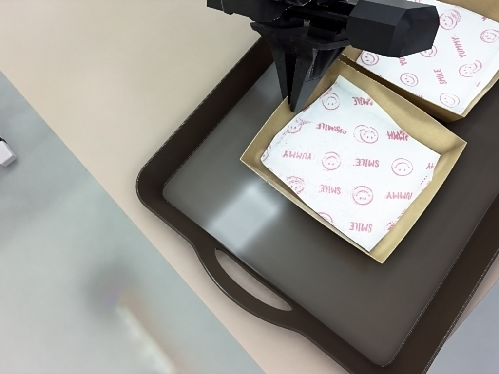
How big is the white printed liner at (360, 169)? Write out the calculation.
Actual size ≈ 12.9 cm
Edge pixels: (296, 115), (407, 208)
Apparent size = √((407 - 296)² + (208 - 115)²) = 145 px
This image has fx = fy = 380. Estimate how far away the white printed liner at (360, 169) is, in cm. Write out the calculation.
Distance = focal length · actual size / apparent size = 380 · 12.9 / 145 = 33.8 cm
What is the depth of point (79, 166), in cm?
143.9
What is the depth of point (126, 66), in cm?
43.7
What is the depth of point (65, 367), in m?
1.194
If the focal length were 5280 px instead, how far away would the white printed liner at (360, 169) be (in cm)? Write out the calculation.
Distance = focal length · actual size / apparent size = 5280 · 12.9 / 145 = 469.7 cm
